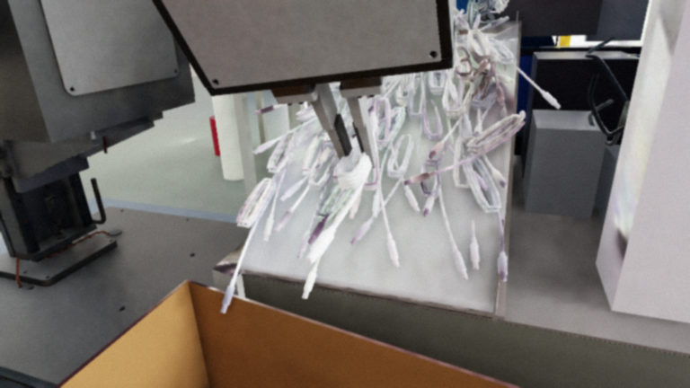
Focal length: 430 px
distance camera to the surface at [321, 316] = 0.46 m
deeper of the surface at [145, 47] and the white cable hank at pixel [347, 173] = The surface at [145, 47]
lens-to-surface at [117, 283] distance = 0.81 m
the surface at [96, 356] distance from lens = 0.36 m
